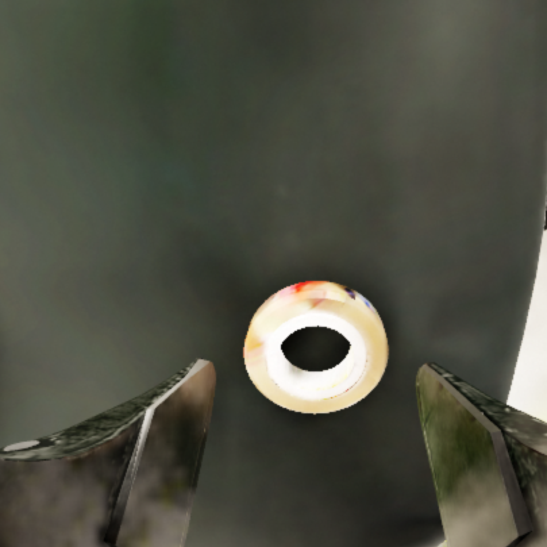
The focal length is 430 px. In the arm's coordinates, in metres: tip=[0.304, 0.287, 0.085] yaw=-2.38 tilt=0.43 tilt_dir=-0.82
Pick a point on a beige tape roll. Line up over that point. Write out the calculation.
Beige tape roll: pixel (349, 305)
Where the gripper would land: (312, 329)
Error right in the picture ≈ 0.012 m
Error up in the picture ≈ 0.017 m
Picture right, in the arm's axes = (cos(yaw), sin(yaw)) = (cos(-2.38), sin(-2.38)) = (-0.724, -0.690)
Picture up, in the arm's axes = (-sin(yaw), cos(yaw)) = (0.690, -0.724)
Move = error right · picture right + error up · picture up = 0.012 · (-0.724, -0.690) + 0.017 · (0.690, -0.724) = (0.003, -0.021) m
New position = tip + move = (0.304, 0.287) + (0.003, -0.021) = (0.307, 0.266) m
Distance to move = √(0.003² + (-0.021)²) = 0.021 m
Lined up before the move (within 0.02 m)? 0.021 ≥ 0.02, so no
